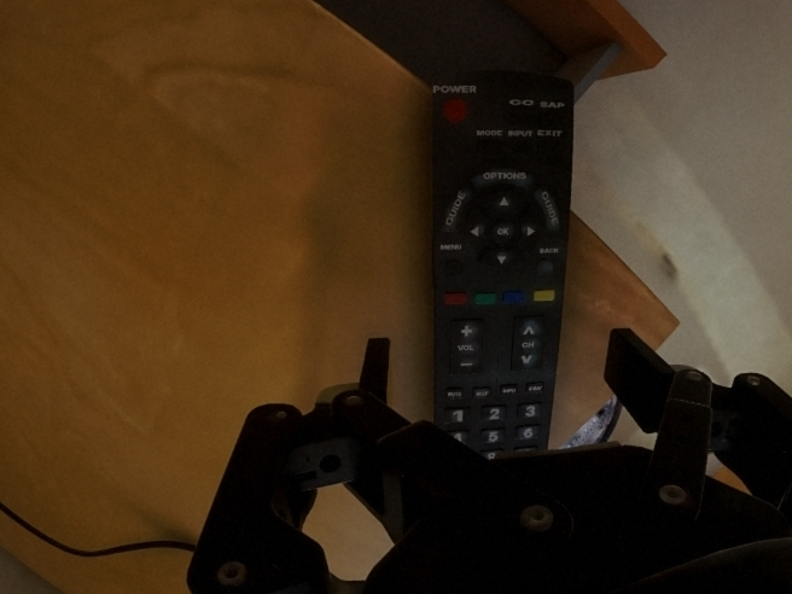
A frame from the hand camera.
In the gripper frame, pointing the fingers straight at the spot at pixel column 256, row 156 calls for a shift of 9.0 cm to the left and 7.0 cm up.
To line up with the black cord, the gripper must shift left.
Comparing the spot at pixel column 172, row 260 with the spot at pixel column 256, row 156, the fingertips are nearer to the spot at pixel column 256, row 156.
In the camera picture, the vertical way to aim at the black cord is down.
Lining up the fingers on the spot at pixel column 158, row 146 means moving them 13.2 cm to the left and 7.8 cm up.
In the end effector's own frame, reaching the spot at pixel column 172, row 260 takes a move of 13.2 cm to the left, 3.0 cm up and 2.2 cm forward.
